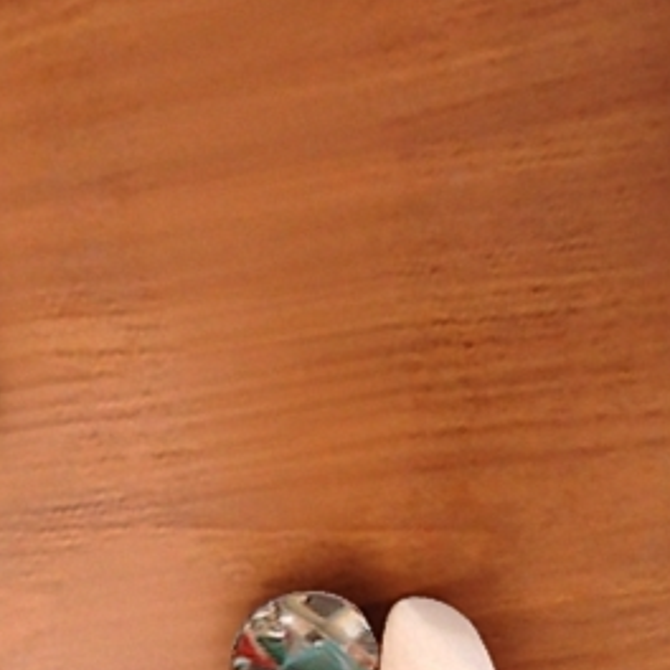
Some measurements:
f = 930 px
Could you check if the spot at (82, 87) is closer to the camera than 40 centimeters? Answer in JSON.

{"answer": true}

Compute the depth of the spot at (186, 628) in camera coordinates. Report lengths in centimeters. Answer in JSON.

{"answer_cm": 23.1}

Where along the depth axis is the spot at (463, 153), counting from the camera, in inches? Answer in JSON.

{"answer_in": 8.5}

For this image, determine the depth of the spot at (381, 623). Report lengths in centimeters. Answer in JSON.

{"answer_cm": 23.2}

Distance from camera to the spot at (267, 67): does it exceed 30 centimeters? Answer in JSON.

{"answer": false}

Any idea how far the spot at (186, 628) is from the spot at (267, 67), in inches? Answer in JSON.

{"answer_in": 5.4}

